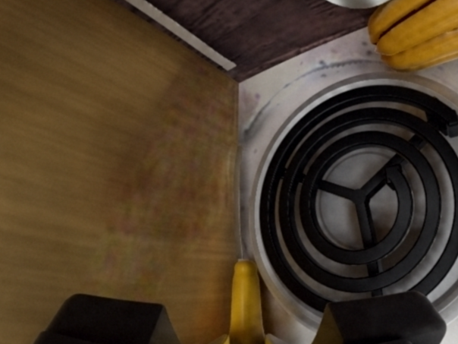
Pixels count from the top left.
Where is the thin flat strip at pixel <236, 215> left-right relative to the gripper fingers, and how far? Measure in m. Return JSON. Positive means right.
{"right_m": -0.004}
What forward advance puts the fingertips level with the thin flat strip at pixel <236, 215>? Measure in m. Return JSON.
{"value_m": 0.057}
